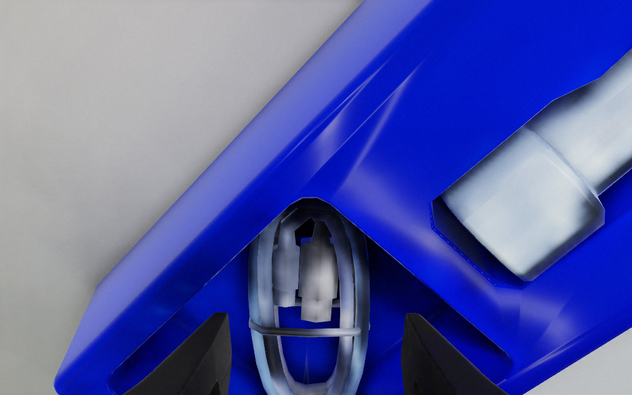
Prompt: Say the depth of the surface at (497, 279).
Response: Its depth is about 0.098 m.

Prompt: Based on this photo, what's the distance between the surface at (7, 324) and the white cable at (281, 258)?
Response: Best guess: 0.085 m.

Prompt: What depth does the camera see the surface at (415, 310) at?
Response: Estimated at 0.135 m.

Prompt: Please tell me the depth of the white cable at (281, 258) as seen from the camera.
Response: Around 0.115 m.

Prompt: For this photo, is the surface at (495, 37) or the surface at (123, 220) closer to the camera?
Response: The surface at (495, 37) is closest.

